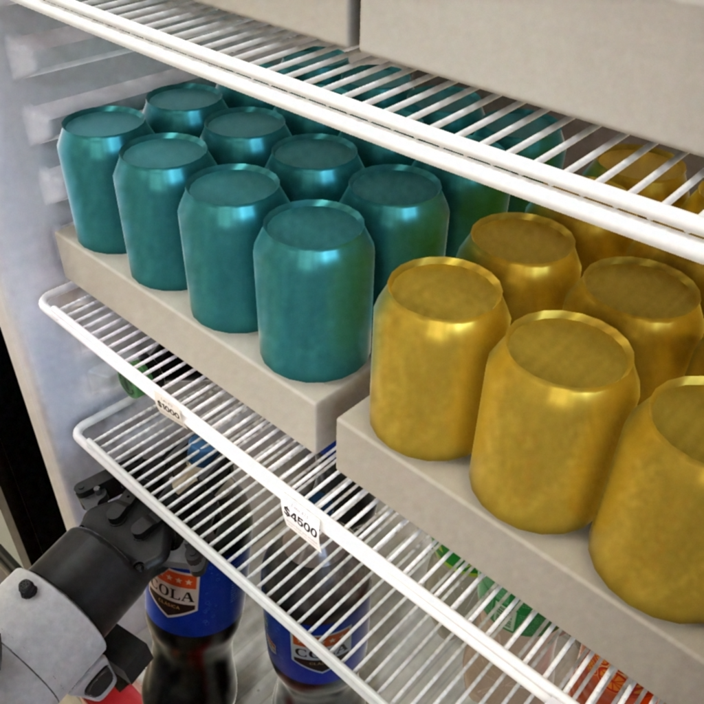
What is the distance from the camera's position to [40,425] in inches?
26.38

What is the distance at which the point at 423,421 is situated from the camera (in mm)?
371

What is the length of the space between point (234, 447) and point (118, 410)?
0.270 m

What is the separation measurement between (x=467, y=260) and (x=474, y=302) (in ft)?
0.106

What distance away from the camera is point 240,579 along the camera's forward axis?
0.539 meters

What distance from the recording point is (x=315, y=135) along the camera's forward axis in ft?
1.646

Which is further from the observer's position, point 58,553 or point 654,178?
point 58,553

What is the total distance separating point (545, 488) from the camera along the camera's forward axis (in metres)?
0.334

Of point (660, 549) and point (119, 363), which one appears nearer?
point (660, 549)

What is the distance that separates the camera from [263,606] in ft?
1.745

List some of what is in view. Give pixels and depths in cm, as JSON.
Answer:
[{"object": "white wire shelf", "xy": [165, 515], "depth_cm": 58.4}]

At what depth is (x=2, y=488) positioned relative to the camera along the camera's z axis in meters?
0.788

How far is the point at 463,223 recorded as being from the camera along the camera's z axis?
1.572ft

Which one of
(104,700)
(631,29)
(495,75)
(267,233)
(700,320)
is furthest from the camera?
(104,700)

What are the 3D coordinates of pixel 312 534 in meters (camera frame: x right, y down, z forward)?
(-0.022, 0.100, 0.422)

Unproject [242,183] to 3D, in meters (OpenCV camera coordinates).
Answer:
(-0.064, -0.098, 0.448)

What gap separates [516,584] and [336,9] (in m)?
0.264

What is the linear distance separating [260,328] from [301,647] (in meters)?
0.331
